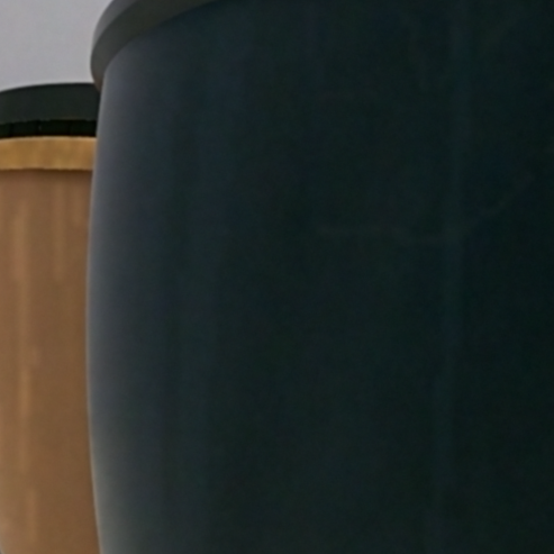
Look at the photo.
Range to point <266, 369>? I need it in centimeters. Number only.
8

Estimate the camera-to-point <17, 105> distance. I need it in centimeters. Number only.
28

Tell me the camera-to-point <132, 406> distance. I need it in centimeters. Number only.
10

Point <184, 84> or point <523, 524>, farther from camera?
point <184, 84>

